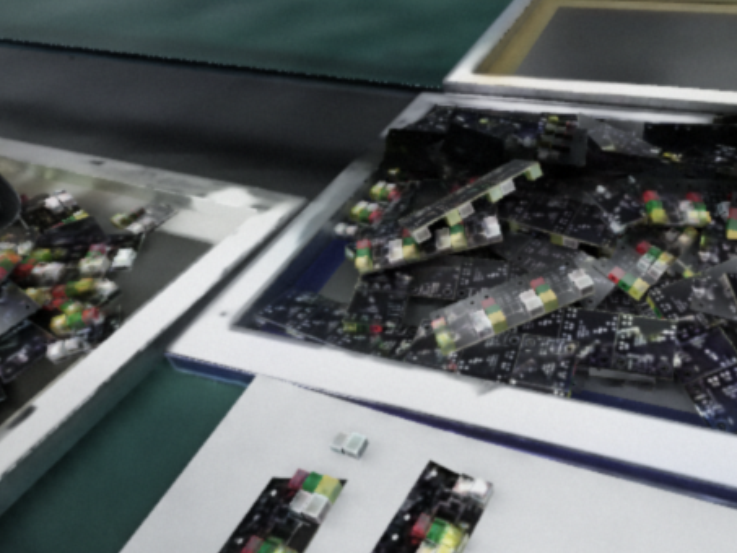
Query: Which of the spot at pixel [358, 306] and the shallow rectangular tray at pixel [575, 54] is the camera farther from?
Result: The shallow rectangular tray at pixel [575, 54] sits farther back.
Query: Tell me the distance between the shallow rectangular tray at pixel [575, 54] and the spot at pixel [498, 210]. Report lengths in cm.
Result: ~41.2 cm
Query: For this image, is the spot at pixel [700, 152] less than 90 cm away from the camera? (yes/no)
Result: Yes
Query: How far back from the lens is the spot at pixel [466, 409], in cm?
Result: Depth: 29.6 cm.
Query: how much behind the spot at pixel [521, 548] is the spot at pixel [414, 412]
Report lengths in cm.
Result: By about 5.9 cm.
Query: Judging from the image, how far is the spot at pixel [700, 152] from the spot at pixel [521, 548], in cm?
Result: Roughly 38.9 cm in a straight line.
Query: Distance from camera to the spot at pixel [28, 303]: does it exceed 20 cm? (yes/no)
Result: Yes
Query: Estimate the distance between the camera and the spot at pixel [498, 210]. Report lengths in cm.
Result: About 37.9 cm from the camera.
